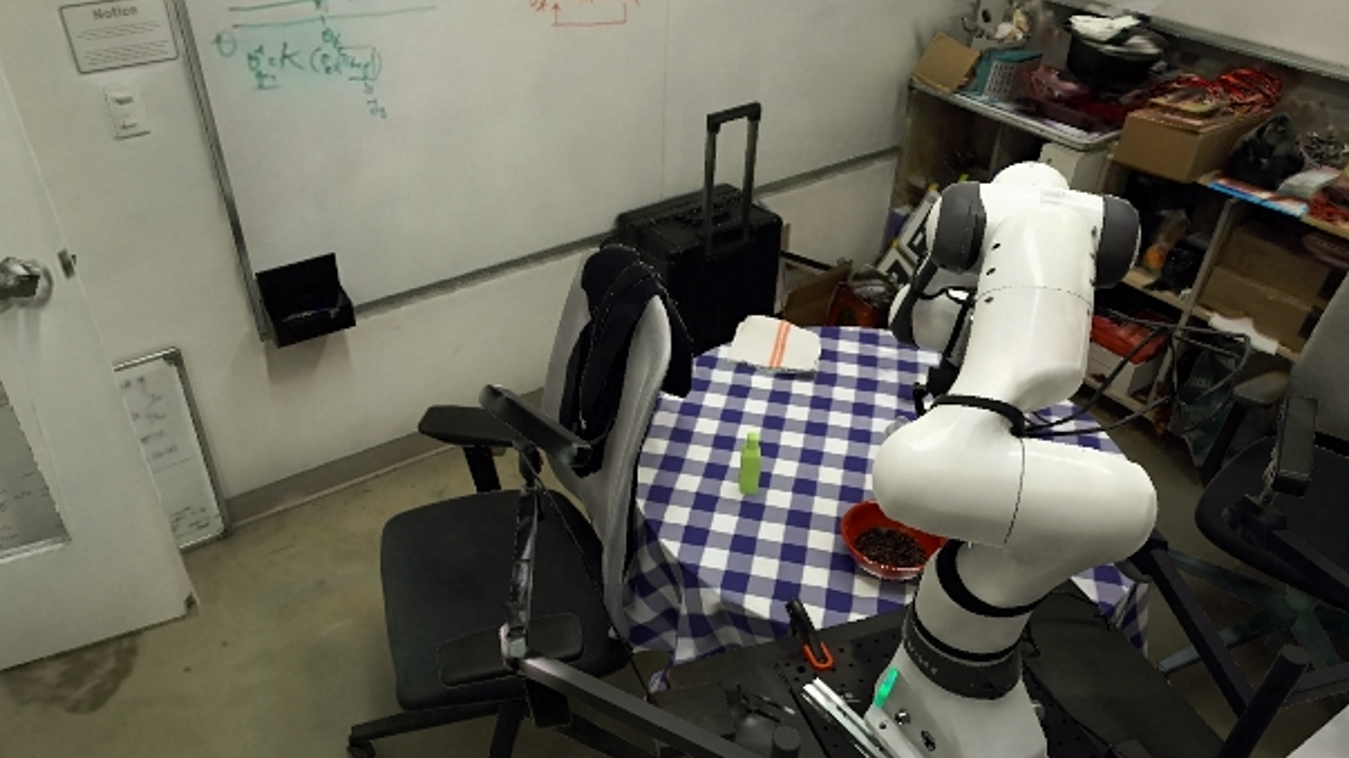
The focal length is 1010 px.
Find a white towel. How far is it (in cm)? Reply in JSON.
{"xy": [772, 347], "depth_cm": 211.2}
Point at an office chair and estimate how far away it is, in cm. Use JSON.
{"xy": [428, 598], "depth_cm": 195.0}
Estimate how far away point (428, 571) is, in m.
2.004
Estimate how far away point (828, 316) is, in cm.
312.0
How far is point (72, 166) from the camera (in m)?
2.139
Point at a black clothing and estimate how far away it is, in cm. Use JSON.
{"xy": [623, 269], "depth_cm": 170.7}
